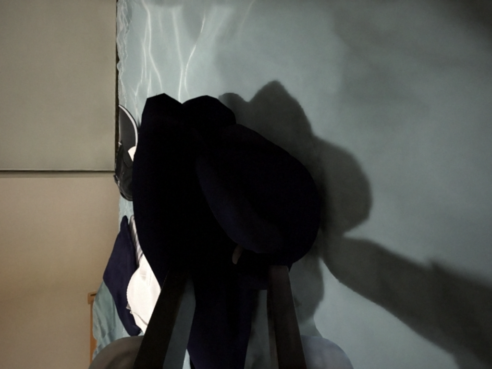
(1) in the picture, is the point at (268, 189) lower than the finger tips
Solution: no
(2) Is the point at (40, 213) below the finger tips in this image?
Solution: no
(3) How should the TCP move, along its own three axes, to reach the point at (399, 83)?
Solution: right: 0.059 m, up: 0.072 m, forward: 0.019 m
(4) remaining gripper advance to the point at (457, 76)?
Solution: about 0.007 m
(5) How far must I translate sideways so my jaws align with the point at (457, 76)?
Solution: right: 0.069 m
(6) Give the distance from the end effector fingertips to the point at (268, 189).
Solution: about 0.040 m
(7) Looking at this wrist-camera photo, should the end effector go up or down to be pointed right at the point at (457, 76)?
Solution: up
